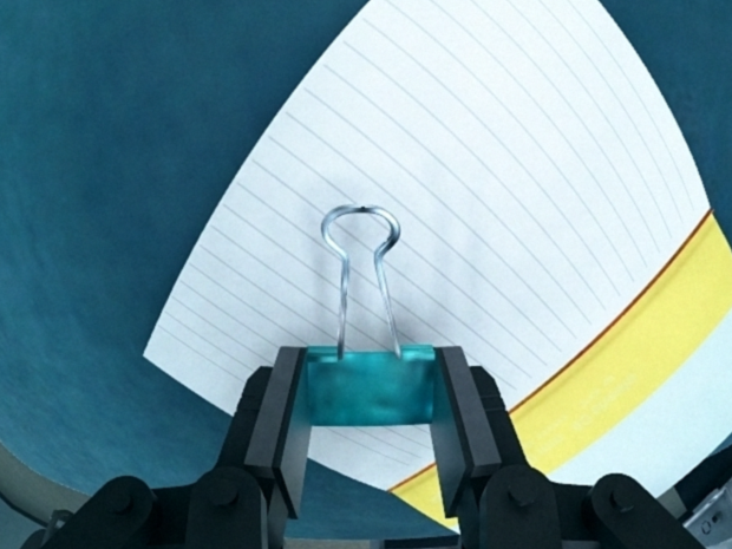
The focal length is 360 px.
Please compute the straight-line distance between the point at (449, 53) and the binder clip seen at (376, 378). I need it in centimeters. Roughly is fine. Just the number. 9
Compare the depth of the point at (619, 437) and the binder clip seen at (376, 378); which is closer to the camera? binder clip seen at (376, 378)
Is distance camera to the point at (679, 461) smaller than 9 cm? Return a boolean. false
does the point at (449, 53) exceed 3 cm in distance from the camera
Return a boolean. true
